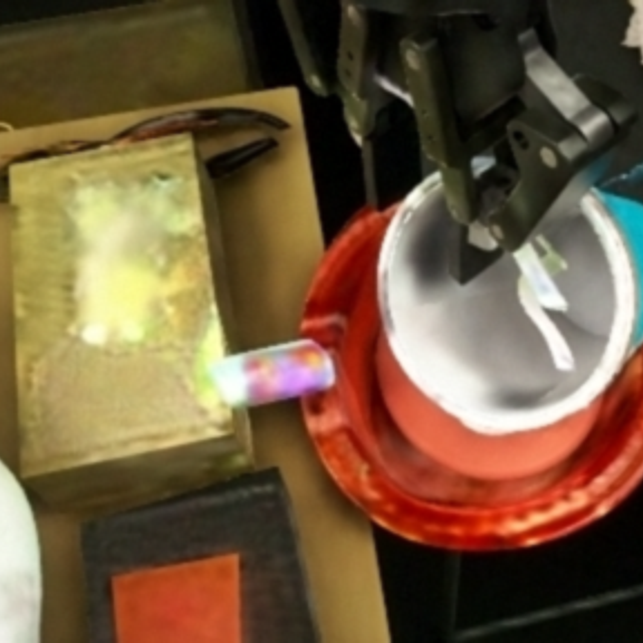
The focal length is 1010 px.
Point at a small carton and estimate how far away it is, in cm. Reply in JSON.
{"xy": [123, 333], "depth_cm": 43.7}
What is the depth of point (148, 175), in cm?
47.6
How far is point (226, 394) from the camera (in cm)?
41.9
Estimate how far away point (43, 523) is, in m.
0.44
